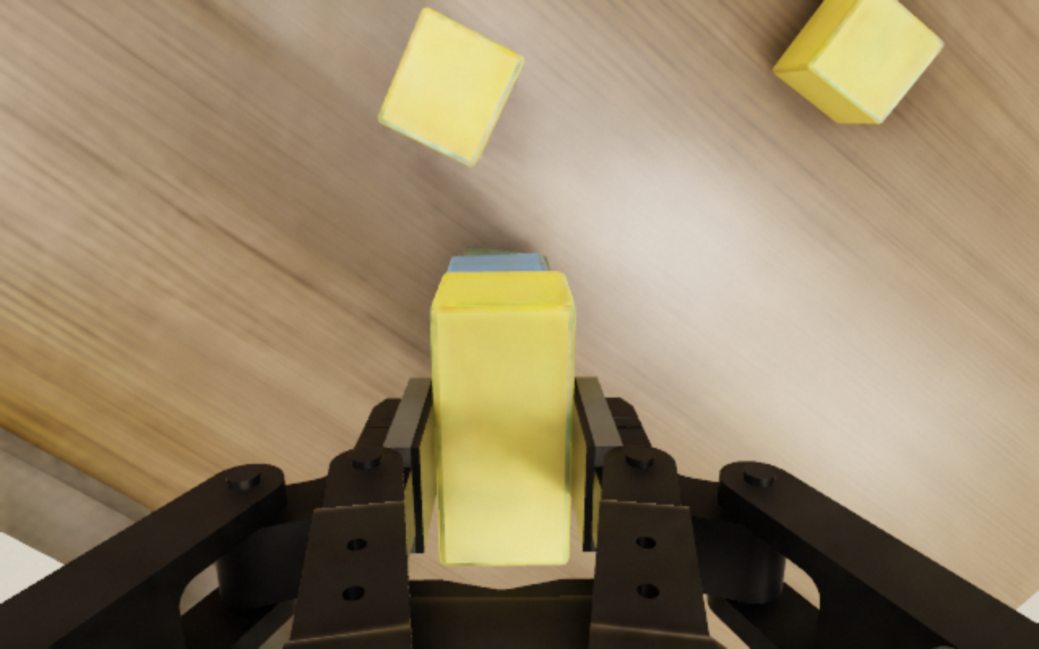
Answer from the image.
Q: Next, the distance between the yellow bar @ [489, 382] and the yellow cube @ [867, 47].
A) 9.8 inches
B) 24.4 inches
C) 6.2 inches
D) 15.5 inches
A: C
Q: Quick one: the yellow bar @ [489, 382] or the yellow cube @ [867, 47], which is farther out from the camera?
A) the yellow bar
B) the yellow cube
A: B
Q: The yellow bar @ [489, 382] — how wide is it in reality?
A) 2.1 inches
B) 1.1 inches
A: B
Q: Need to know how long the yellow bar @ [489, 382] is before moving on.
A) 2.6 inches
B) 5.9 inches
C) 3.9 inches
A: A
